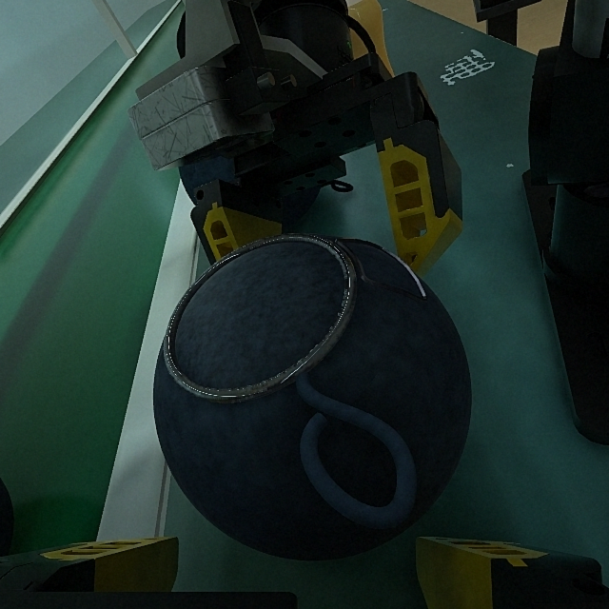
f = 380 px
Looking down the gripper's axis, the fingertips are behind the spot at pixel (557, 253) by 0.045 m.
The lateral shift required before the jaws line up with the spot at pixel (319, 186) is 0.016 m to the right.
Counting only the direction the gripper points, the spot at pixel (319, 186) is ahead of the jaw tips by 0.168 m.
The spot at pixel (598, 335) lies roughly 0.173 m from the fingertips.
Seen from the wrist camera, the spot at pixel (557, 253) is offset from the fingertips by 0.138 m to the right.
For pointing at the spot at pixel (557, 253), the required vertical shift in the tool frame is up.
